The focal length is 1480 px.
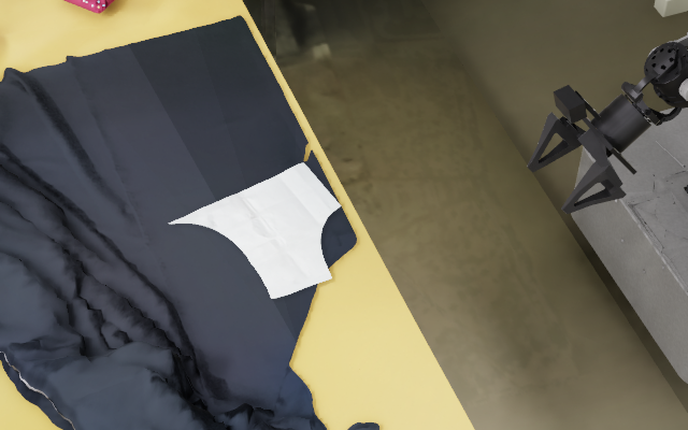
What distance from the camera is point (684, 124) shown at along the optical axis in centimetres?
282.9

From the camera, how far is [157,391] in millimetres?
1768

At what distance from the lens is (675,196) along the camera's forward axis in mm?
2707

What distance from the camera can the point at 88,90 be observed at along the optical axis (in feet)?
7.12

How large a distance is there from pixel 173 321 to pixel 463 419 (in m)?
0.39

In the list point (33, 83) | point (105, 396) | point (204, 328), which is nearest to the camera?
point (105, 396)

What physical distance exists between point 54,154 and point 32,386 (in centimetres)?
40.9

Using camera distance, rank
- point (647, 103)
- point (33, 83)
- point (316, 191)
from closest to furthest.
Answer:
point (316, 191) → point (33, 83) → point (647, 103)

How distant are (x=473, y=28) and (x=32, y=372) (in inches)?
71.95

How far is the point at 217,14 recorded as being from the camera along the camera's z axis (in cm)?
229.5

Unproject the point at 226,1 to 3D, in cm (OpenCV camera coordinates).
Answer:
(-18.4, -33.4, 231.6)

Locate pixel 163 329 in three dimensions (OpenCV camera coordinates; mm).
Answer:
(-228, 145, 1873)

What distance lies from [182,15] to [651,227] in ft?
3.08

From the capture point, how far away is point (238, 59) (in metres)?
2.22

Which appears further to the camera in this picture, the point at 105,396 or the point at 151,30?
the point at 151,30

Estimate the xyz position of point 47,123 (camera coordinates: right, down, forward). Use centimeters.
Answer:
(-42.3, -13.1, 211.7)

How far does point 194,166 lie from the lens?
81.66 inches

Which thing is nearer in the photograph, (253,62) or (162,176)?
(162,176)

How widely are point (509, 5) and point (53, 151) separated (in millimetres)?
1611

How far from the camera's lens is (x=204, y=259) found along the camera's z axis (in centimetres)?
196.1

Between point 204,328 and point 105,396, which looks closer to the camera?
point 105,396

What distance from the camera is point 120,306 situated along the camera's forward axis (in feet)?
6.19

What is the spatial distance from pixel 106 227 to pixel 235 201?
0.18 meters
